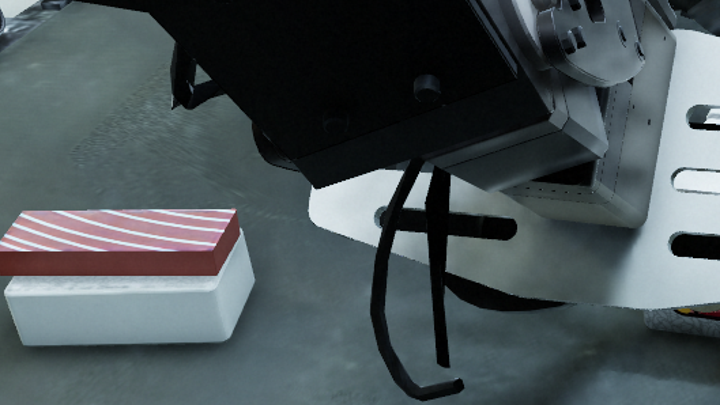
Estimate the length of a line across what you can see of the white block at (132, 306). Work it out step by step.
Real size ≈ 7.8 cm
Endpoints: (17, 330), (254, 281)
Size in pixels = sqrt((254 - 17)^2 + (330 - 281)^2) = 242 px
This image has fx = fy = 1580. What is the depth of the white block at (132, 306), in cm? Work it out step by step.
Distance = focal length * real size / size in pixels = 1580 * 7.8 / 242 = 50.9 cm
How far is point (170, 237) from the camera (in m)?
0.497
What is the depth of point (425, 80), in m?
0.241
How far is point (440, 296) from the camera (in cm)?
33.7
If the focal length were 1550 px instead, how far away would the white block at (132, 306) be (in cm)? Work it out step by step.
Distance = focal length * real size / size in pixels = 1550 * 7.8 / 242 = 50.0 cm
